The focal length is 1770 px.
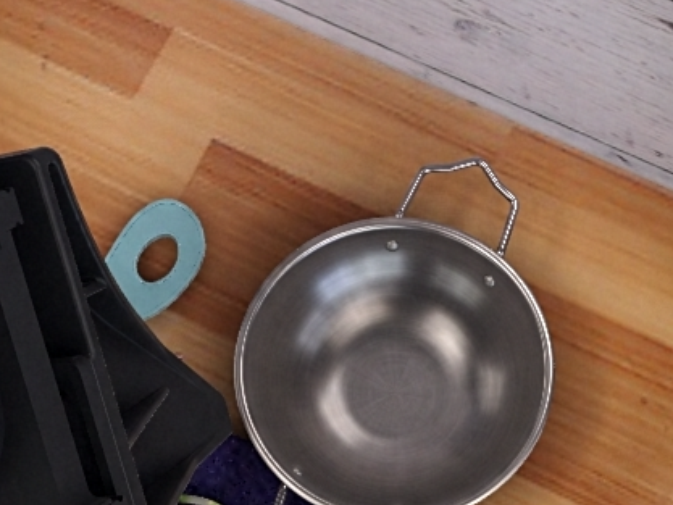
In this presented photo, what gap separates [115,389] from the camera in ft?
1.529

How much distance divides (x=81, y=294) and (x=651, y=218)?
0.761ft

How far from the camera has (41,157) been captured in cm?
42.6

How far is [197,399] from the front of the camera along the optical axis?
500 millimetres

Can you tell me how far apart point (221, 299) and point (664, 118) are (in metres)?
0.155

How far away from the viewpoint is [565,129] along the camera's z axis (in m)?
0.591

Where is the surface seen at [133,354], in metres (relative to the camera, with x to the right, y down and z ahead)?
(-0.054, 0.027, 0.476)

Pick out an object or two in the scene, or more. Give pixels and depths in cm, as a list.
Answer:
- silver metal container [370, 315]: 57.7 cm
- light blue hairbrush [152, 223]: 59.2 cm

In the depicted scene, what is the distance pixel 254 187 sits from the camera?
0.600 metres

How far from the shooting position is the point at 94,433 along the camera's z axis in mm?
430

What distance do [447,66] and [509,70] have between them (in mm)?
27

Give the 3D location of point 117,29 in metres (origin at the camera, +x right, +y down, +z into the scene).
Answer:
(-0.076, -0.077, 0.622)

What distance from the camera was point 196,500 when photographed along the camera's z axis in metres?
0.539

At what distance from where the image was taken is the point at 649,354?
574 mm

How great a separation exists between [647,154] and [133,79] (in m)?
0.178
